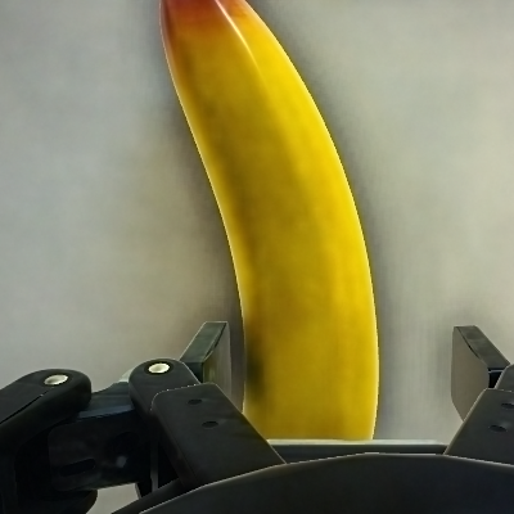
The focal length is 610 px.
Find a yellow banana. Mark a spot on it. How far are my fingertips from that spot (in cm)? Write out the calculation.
Where the fingertips would meet: at (340, 353), depth: about 17.5 cm
Yellow banana: at (240, 118), depth: about 14.3 cm
Ahead = object depth - fingertip depth = 14.3 - 17.5 = -3.2 cm
Right of the fingertips: about -2.4 cm
Down from the fingertips: about -6.0 cm
Straight-line distance = sqrt(ahead^2 + right^2 + down^2) = sqrt((-3.2)^2 + (-2.4)^2 + (-6.0)^2) = 7.2 cm
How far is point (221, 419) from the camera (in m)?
0.09
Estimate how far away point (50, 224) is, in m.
0.18
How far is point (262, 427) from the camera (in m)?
0.15
